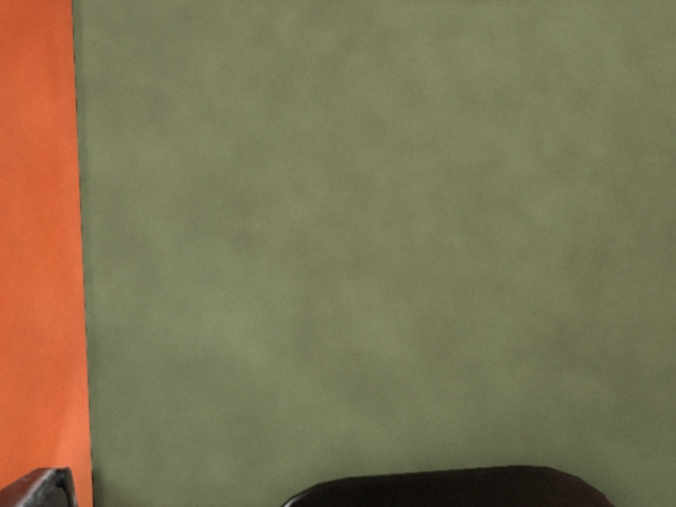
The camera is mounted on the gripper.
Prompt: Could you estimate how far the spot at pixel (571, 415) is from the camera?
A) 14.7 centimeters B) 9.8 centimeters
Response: B) 9.8 centimeters

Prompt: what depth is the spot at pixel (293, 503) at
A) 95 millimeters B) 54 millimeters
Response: A) 95 millimeters

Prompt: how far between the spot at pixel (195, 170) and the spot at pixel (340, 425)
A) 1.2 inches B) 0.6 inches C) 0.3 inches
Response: A) 1.2 inches

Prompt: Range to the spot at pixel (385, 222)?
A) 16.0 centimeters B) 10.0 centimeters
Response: B) 10.0 centimeters

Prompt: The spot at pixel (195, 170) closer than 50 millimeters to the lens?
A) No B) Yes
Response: A) No

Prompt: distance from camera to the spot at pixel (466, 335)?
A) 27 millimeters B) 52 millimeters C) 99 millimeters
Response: C) 99 millimeters

